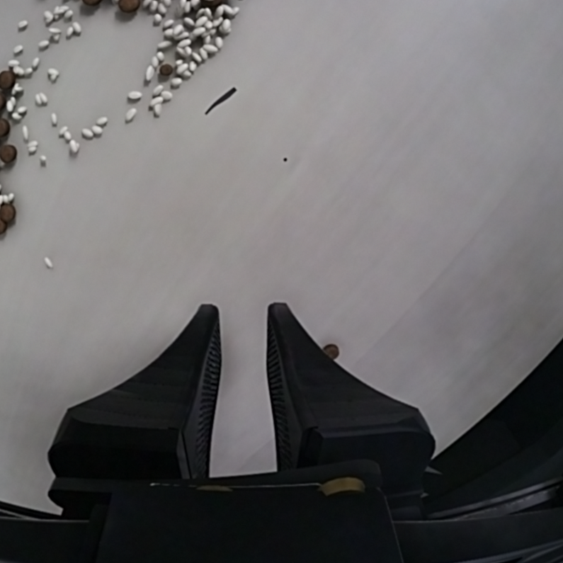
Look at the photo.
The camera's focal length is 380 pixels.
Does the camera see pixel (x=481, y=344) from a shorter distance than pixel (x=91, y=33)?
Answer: no
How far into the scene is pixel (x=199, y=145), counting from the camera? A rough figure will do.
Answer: The range from the camera to pixel (x=199, y=145) is 0.12 m.
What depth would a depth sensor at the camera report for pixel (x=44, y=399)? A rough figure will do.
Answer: Pixel (x=44, y=399) has a depth from the camera of 0.17 m.
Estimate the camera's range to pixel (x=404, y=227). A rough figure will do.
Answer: Looking through the camera, pixel (x=404, y=227) is about 0.15 m away.
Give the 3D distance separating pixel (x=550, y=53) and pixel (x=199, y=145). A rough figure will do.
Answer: The distance from pixel (x=550, y=53) to pixel (x=199, y=145) is 0.16 m.
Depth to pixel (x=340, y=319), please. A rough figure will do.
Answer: The z-distance from the camera to pixel (x=340, y=319) is 0.16 m.
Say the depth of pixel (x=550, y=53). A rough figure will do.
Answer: Measured from the camera, pixel (x=550, y=53) is 0.11 m away.
